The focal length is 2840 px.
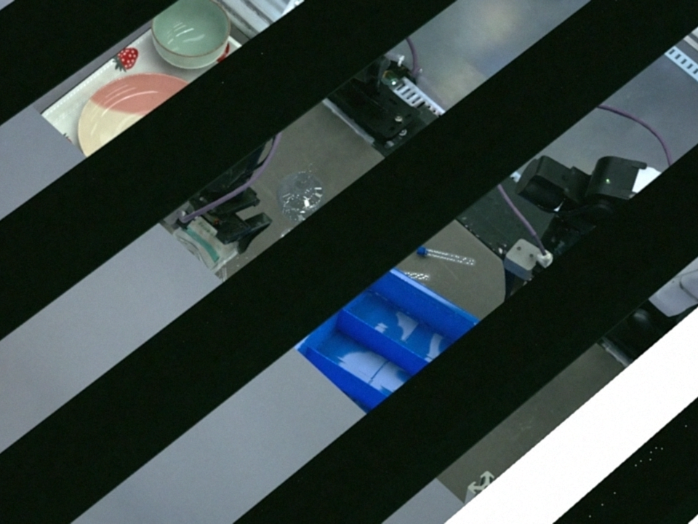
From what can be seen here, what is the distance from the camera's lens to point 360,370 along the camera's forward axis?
4.109 meters

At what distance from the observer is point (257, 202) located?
400.4cm

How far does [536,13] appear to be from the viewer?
177.27 inches

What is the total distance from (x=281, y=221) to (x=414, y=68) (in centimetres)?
34.5

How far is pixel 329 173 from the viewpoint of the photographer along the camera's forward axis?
14.138 feet

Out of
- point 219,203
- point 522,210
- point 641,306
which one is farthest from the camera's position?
point 522,210

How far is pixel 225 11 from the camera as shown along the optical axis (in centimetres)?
437.9

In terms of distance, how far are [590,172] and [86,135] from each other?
2.520 ft

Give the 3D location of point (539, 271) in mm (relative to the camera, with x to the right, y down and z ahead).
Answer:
(257, 12, 3848)

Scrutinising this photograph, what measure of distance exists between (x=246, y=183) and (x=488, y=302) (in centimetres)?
55.8

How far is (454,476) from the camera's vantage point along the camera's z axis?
4032 mm

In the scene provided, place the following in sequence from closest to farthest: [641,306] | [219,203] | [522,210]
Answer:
[219,203] < [641,306] < [522,210]

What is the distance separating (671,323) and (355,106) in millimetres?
614

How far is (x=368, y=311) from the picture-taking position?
4.167m

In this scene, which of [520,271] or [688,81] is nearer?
[520,271]

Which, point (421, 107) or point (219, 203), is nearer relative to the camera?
point (219, 203)

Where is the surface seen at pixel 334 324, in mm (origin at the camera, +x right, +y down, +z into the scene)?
(-21, 92, 4137)

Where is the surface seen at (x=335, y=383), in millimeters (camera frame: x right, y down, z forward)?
(-19, 174, 4085)

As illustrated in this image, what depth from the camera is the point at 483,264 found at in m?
4.235

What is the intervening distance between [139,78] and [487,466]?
32.64 inches

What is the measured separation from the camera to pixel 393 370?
411.3cm

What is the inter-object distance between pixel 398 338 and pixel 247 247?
0.877 feet
